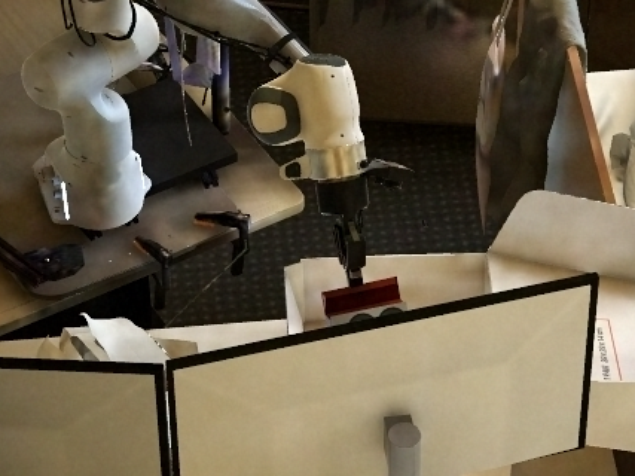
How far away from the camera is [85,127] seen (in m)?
5.002

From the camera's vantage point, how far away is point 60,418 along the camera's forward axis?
13.410ft

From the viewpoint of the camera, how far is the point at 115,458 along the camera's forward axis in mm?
4160

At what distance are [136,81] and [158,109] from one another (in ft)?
0.459

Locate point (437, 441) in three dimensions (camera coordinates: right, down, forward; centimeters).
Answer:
(17.0, 28.7, 425.5)

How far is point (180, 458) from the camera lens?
4184 mm

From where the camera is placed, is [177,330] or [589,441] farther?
[177,330]

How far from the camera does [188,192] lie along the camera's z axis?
17.315ft

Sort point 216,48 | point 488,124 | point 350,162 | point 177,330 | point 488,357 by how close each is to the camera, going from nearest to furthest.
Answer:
1. point 488,357
2. point 350,162
3. point 177,330
4. point 216,48
5. point 488,124

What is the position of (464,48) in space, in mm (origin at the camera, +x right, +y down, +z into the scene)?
(309, -398, 6319)

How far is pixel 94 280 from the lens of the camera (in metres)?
5.117

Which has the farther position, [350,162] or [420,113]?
[420,113]

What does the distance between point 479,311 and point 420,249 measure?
2197 millimetres

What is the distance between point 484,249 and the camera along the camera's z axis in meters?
6.322

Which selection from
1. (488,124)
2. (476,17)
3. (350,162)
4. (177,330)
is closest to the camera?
(350,162)

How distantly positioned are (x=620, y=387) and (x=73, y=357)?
847 mm

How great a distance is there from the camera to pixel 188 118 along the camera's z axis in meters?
5.358

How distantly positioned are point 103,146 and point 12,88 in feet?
1.587

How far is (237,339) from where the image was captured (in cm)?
484.7

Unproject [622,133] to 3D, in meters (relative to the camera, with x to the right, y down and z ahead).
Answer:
(0.554, -0.191, 5.481)

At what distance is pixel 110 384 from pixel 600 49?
2.460 meters

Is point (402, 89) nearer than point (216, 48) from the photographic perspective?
No

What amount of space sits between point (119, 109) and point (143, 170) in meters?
0.249
